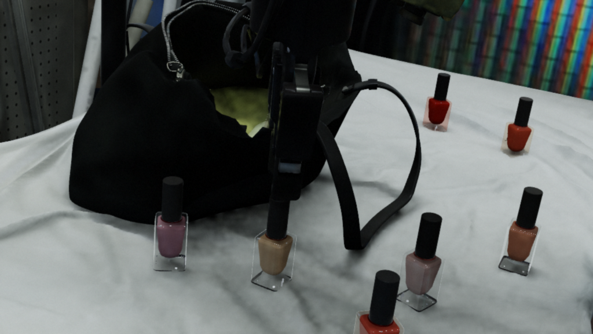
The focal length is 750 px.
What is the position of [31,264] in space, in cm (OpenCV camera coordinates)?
(-22.1, 8.1, 62.6)

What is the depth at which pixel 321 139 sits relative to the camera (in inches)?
25.53

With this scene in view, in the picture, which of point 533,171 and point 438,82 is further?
point 438,82

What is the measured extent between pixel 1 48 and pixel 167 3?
0.363 metres

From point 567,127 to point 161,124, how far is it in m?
0.681

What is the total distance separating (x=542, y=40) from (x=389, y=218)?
104.2 centimetres

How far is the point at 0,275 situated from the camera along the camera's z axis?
1.988 ft

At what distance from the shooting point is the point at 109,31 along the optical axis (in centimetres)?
84.4

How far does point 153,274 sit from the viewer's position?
2.066ft

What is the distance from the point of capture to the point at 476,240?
2.471ft

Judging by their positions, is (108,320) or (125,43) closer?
(108,320)

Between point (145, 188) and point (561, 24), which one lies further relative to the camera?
point (561, 24)

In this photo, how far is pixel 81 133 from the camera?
0.722m

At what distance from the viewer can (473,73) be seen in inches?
69.35

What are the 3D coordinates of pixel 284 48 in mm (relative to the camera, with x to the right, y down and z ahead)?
(-9, -85, 543)

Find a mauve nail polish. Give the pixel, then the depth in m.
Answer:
[422,279], 0.608 m

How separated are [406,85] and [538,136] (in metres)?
0.252

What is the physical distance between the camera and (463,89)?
49.10 inches
